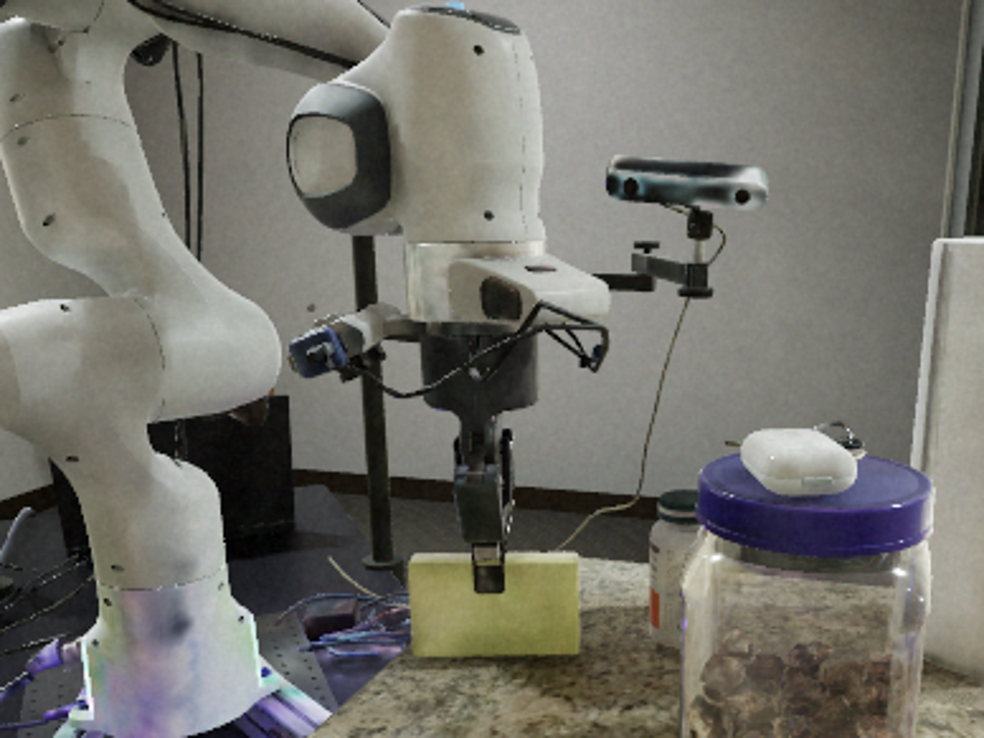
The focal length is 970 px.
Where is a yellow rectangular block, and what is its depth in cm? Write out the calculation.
Pixel: (488, 627)
Edges: (411, 604), (578, 604)
Size in the image = 578 - 411 = 167 px
Real size ≈ 11.2 cm
Depth = focal length · real size / size in the image = 970 · 11.2 / 167 = 65.1 cm
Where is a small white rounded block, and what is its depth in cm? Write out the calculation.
Pixel: (784, 475)
Edges: (743, 461), (854, 461)
Size in the image = 854 - 743 = 111 px
Real size ≈ 5.3 cm
Depth = focal length · real size / size in the image = 970 · 5.3 / 111 = 46.3 cm
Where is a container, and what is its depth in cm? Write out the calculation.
Pixel: (782, 640)
Edges: (679, 684), (917, 697)
Size in the image = √((917 - 679)² + (697 - 684)²) = 238 px
Real size ≈ 11.0 cm
Depth = focal length · real size / size in the image = 970 · 11.0 / 238 = 44.8 cm
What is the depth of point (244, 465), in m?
1.551
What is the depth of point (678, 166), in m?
1.035
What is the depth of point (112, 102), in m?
0.828
